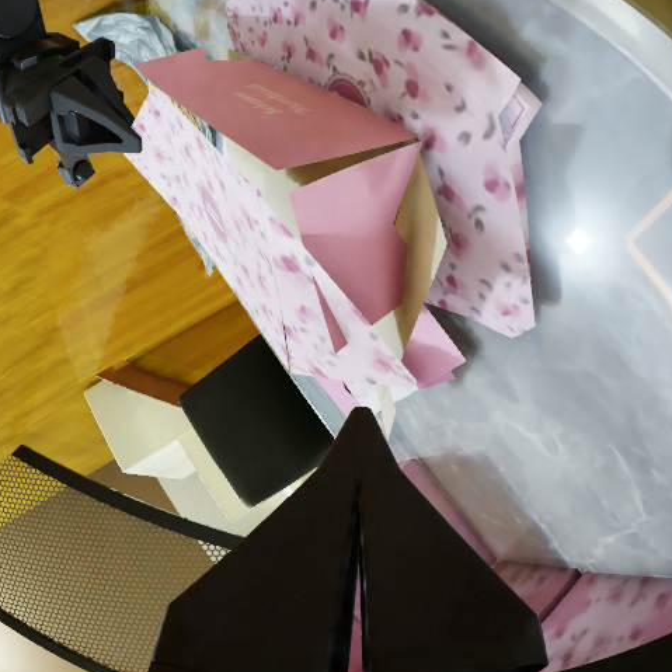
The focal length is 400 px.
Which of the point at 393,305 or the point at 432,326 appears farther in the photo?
the point at 432,326

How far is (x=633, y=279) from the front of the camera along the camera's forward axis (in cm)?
11.3

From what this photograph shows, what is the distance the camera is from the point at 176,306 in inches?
43.41

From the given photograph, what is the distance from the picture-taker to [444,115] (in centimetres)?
13.0

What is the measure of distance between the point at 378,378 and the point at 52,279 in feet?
2.703

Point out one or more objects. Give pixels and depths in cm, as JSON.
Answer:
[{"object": "pink floral flat cardboard", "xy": [320, 28], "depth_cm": 15.3}, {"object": "pink floral box", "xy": [375, 197], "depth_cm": 14.2}]

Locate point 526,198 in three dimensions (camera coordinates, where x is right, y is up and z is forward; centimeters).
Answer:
(7.4, 5.2, 13.6)

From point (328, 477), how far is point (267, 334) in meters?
0.158

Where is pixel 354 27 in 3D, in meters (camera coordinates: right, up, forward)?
(0.007, 0.132, 0.136)

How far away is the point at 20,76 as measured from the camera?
192mm

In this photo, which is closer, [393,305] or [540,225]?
[540,225]

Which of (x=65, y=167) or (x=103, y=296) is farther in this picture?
(x=103, y=296)

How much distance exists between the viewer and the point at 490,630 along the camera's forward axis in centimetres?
3.3

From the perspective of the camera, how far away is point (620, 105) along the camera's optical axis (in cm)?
8.5

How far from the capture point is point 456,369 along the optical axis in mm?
242

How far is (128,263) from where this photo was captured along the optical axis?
0.822 m

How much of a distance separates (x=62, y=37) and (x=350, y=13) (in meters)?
0.266

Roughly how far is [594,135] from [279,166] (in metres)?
0.104
